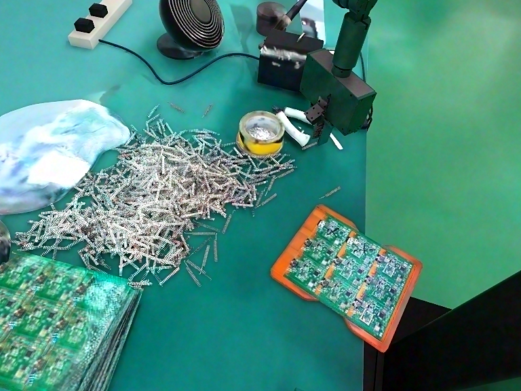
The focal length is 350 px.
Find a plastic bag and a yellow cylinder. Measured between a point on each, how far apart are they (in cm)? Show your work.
Plastic bag: at (71, 135), depth ≈ 70.0 cm
Yellow cylinder: at (254, 138), depth ≈ 71.4 cm
Difference in the image plane ≈ 36.8 cm
Depth difference = 71.4 - 70.0 = 1.4 cm
Distance = sqrt(difference in the image plane^2 + depth difference^2) = sqrt(36.8^2 + 1.4^2) = 36.8 cm
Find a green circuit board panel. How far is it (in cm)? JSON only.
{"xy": [121, 299], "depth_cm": 49.4}
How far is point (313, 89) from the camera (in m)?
0.687
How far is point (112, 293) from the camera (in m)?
0.492
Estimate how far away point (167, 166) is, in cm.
68.1
